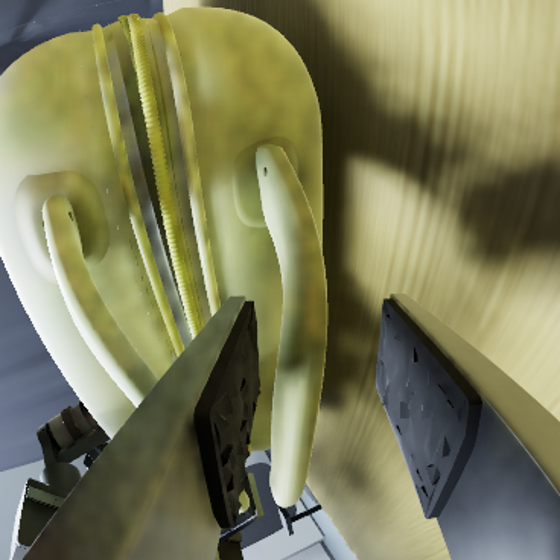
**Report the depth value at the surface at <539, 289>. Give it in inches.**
~2.8 inches

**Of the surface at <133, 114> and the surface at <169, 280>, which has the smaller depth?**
the surface at <133, 114>

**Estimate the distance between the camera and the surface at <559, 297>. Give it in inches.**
~2.6 inches

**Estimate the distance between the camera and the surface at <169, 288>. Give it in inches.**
~4.7 inches

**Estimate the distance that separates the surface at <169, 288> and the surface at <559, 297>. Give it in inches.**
~5.0 inches

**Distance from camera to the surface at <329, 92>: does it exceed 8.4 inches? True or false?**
false

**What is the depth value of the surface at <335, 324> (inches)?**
~7.3 inches

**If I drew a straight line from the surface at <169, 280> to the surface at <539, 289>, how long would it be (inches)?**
~4.8 inches

